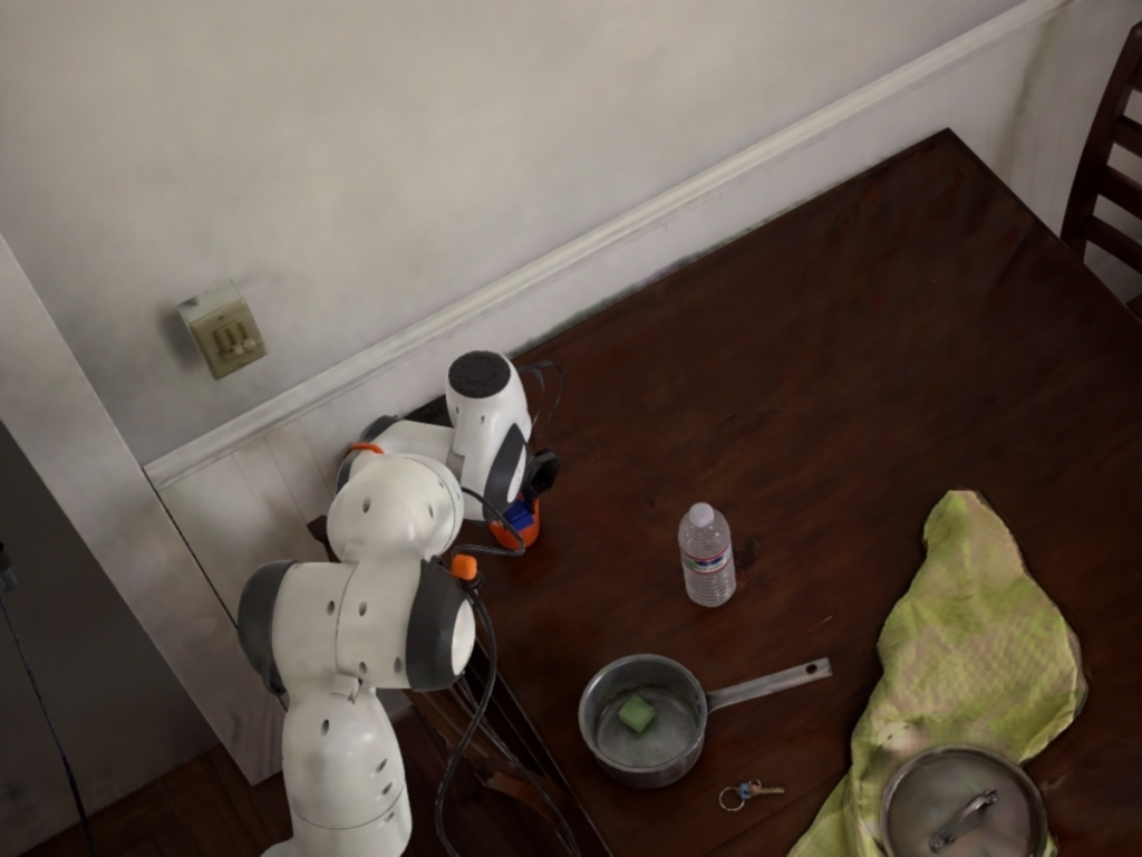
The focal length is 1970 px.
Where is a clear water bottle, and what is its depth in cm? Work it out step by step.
Position in the image: (715, 562)
Endpoints: (681, 561), (732, 554)
Size in pixels = sqrt((732 - 681)**2 + (561 - 554)**2) = 51 px
Real size ~ 6.3 cm
Depth = focal length * real size / size in pixels = 1970 * 6.3 / 51 = 243.4 cm
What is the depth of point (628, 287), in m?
2.79
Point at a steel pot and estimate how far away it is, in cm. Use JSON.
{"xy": [677, 739], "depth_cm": 241.7}
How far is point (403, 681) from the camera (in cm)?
176.2
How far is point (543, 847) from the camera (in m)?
3.17
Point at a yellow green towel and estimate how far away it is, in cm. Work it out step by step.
Position in the image: (1015, 681)
Endpoints: (883, 674), (1049, 743)
Size in pixels = sqrt((1049 - 883)**2 + (743 - 674)**2) = 180 px
Real size ~ 21.4 cm
Depth = focal length * real size / size in pixels = 1970 * 21.4 / 180 = 234.2 cm
